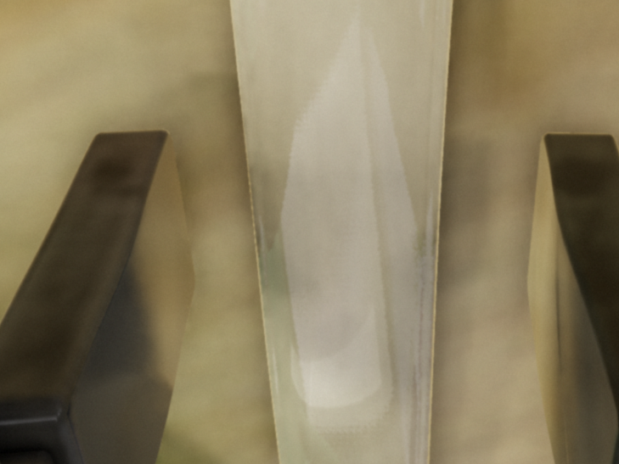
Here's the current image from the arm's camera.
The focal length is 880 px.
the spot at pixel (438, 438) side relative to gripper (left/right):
right
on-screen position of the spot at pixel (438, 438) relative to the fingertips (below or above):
below
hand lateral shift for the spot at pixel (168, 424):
left: 0.030 m
